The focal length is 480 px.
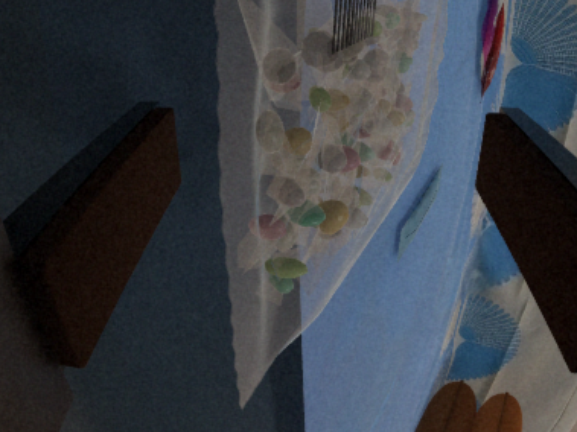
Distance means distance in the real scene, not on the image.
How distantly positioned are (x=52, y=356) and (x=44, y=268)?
0.041 ft

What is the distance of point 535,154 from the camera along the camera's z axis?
62 millimetres

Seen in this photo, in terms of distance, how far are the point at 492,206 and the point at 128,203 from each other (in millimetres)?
57

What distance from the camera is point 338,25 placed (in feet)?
0.237

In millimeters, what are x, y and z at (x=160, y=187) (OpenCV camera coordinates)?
(-21, -4, 77)

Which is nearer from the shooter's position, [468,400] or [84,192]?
[84,192]

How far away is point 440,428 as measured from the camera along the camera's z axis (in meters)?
0.794

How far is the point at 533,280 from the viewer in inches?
2.30

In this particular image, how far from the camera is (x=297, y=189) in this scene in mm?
84

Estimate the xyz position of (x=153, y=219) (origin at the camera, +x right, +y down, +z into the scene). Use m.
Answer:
(-0.021, 0.001, 0.074)

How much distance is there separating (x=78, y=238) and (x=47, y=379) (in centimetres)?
1.6

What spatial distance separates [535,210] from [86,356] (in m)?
0.058

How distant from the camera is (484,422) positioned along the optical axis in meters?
0.798

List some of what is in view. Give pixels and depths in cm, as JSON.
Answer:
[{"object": "light blue stick sachet", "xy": [423, 201], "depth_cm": 27.0}]

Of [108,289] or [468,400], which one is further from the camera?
[468,400]

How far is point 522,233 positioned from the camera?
62mm

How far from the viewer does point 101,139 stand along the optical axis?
0.221 feet
